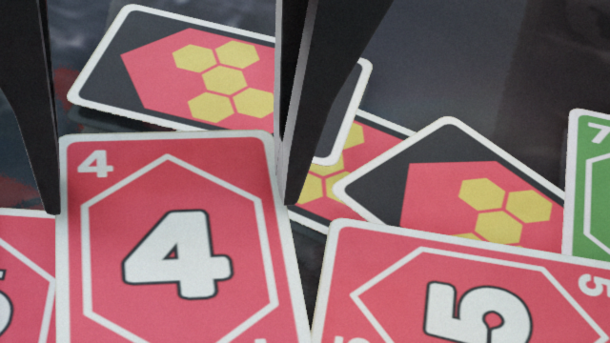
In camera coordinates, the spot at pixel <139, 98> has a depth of 0.41 metres.
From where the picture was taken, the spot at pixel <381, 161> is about 0.40 metres away.
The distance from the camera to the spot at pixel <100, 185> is 0.32 metres.
